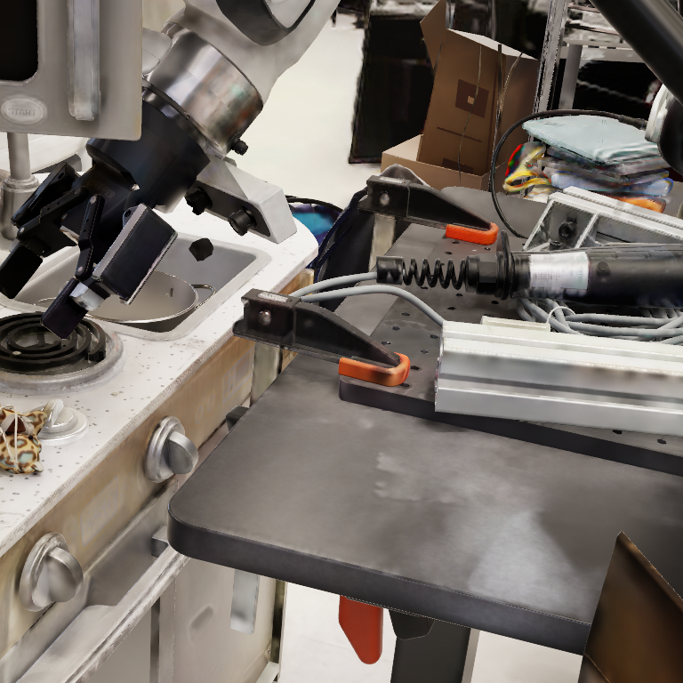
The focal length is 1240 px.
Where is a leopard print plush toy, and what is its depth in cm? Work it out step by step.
Position in the image: (18, 440)
Opposite edges: (8, 472), (12, 405)
Size in the image = √((12 − 8)² + (472 − 405)²) = 67 px
Real size ≈ 4.7 cm
Depth = focal length × real size / size in the image = 1240 × 4.7 / 67 = 87.0 cm
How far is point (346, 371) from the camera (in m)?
0.720
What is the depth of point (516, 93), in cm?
244.7
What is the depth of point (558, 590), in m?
0.579
